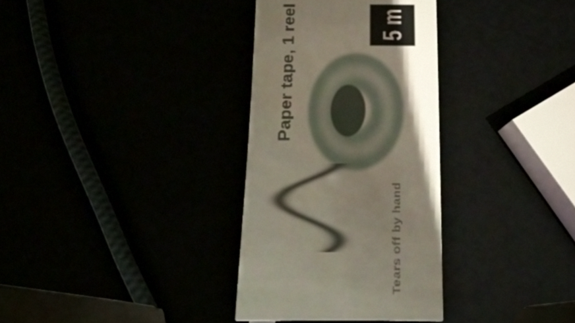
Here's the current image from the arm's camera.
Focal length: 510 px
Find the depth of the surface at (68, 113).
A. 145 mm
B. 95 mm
A. 145 mm
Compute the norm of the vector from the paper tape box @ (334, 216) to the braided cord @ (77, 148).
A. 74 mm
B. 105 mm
A. 74 mm
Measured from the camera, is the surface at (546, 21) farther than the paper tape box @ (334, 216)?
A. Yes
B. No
A. Yes
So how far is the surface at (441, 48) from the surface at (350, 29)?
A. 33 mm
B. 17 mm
A. 33 mm
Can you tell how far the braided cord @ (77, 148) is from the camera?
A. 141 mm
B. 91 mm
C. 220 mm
A. 141 mm
